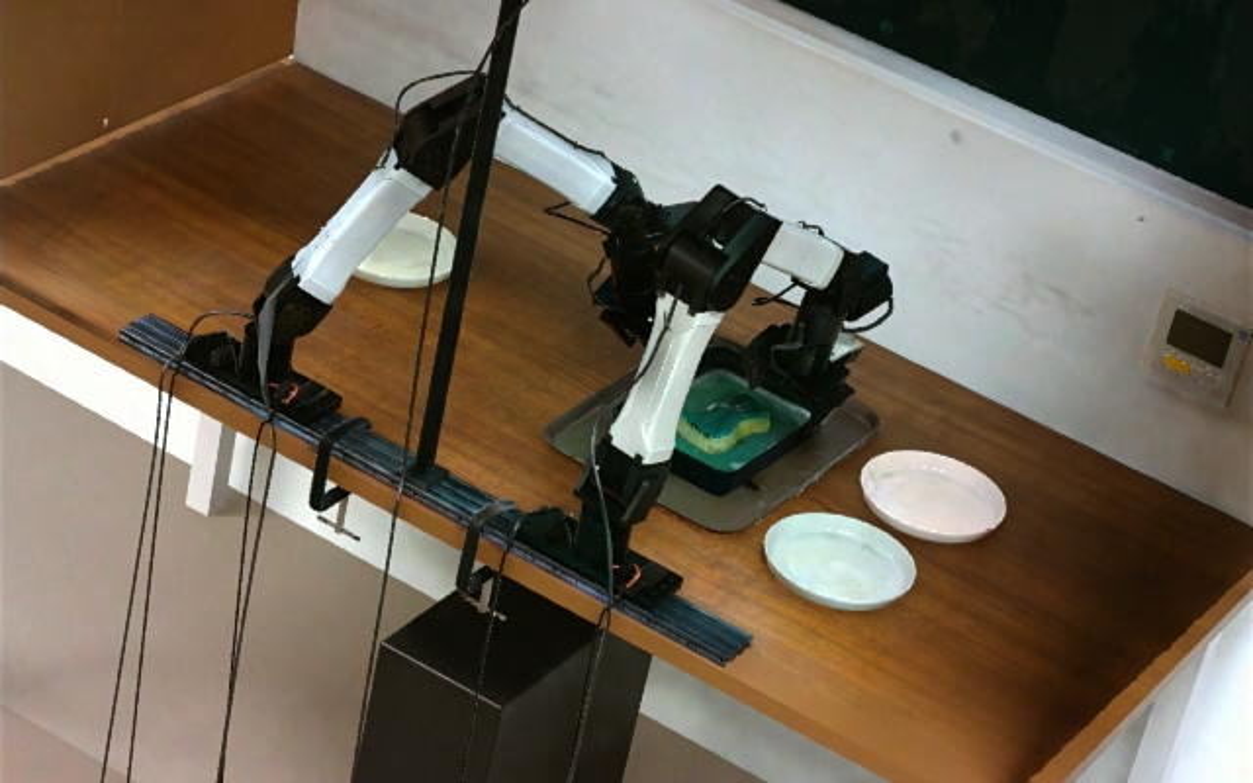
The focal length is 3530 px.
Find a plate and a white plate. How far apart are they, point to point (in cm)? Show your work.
Plate: at (823, 564), depth ≈ 422.0 cm
White plate: at (925, 498), depth ≈ 439.6 cm
Offset across the image ≈ 15.5 cm
Depth offset = 439.6 - 422.0 = 17.6 cm
Distance = √(offset across the image² + depth offset²) = √(15.5² + 17.6²) = 23.5 cm
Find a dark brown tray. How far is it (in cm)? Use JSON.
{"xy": [758, 494], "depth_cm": 433.0}
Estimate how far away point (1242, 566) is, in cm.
441.1
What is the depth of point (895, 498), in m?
4.38
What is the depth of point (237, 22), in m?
4.95
